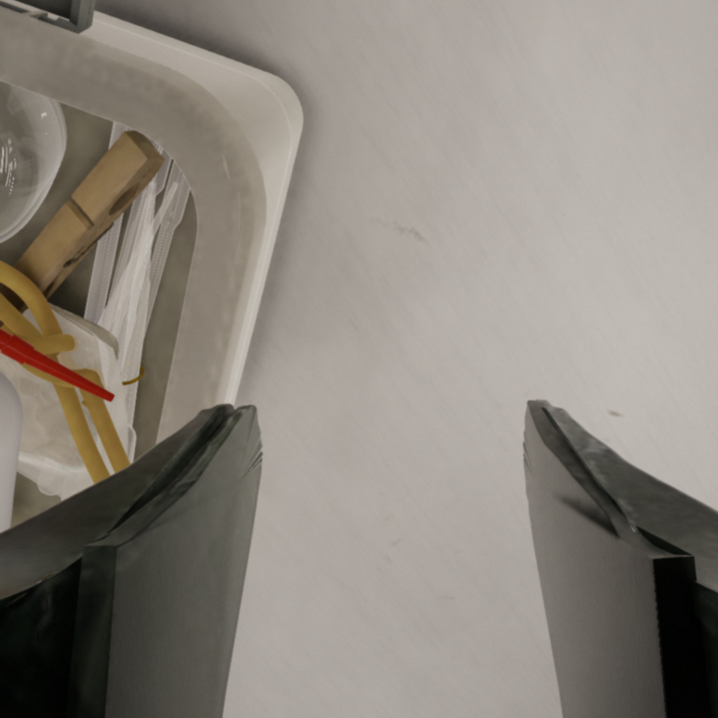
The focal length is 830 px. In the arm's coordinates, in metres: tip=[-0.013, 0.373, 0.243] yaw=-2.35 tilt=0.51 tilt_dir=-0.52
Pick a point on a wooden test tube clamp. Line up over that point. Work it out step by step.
Wooden test tube clamp: at (55, 259)
Going straight down, the gripper lands at: (470, 134)
Error right in the picture ≈ -0.157 m
Error up in the picture ≈ -0.043 m
Picture right, in the arm's axes = (cos(yaw), sin(yaw)) = (cos(-2.35), sin(-2.35)) = (-0.703, -0.711)
Picture up, in the arm's axes = (-sin(yaw), cos(yaw)) = (0.711, -0.703)
Move = error right × picture right + error up × picture up = -0.157 × (-0.703, -0.711) + (-0.043) × (0.711, -0.703) = (0.080, 0.142) m
Target = tip + move = (-0.013, 0.373) + (0.080, 0.142) = (0.067, 0.515) m
Length of the move = √(0.080² + 0.142²) = 0.163 m
Already lined up (within 0.02 m)? 0.163 ≥ 0.02, so no
